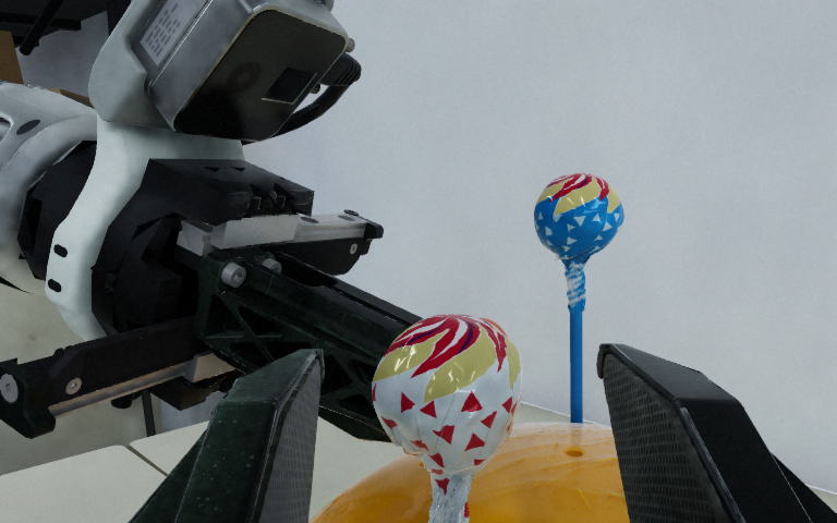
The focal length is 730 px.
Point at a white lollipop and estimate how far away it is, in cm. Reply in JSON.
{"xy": [425, 403], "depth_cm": 10.9}
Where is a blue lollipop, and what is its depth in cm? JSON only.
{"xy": [591, 213], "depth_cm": 19.8}
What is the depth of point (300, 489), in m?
0.093
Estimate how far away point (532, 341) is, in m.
0.907
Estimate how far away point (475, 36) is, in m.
0.923
